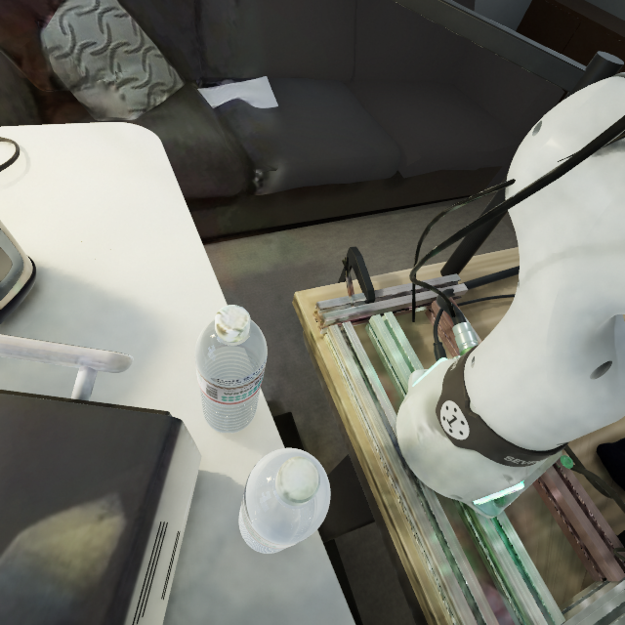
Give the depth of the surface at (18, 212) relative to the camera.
55.6 cm
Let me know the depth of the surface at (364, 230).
184.2 cm
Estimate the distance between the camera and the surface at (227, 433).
43.0 cm
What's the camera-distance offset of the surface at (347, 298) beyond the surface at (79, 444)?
37.8 cm
